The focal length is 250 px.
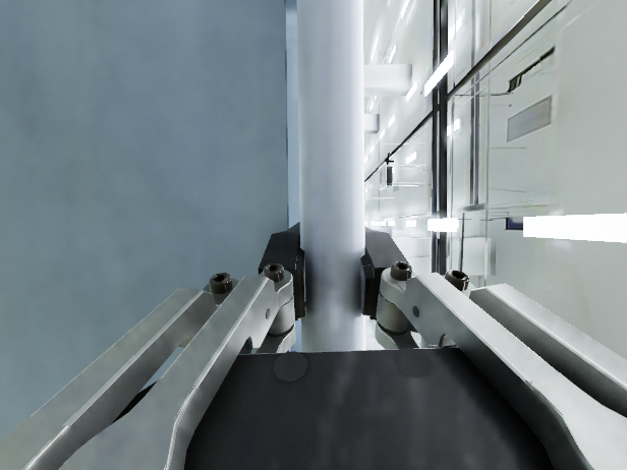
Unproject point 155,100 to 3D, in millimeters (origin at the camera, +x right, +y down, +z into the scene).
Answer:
(-95, -81, 149)

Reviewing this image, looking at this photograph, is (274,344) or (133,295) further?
(133,295)

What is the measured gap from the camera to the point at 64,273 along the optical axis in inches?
6.28

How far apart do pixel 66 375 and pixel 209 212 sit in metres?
0.14

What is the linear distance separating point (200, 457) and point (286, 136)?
14.0cm

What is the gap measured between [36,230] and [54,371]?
92mm

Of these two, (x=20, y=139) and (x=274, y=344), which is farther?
(x=20, y=139)

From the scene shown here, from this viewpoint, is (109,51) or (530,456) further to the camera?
(109,51)

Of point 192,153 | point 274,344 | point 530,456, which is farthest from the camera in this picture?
point 192,153

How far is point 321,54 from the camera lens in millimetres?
79

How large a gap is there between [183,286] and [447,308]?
14.9 centimetres

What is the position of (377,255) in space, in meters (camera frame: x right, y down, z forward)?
(0.021, 0.007, 0.080)

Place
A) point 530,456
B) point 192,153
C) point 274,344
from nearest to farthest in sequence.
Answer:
point 530,456
point 274,344
point 192,153

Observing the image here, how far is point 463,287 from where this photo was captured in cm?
6.0

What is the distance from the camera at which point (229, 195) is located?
146 millimetres

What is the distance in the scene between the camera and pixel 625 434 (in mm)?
26

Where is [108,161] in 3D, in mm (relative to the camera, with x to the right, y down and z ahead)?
(-126, -46, 154)

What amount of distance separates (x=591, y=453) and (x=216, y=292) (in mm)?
63

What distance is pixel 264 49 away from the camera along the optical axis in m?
0.14

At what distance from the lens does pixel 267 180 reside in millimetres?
144

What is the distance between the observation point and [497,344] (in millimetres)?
37

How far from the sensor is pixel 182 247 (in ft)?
0.49

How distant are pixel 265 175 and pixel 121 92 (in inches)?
4.06
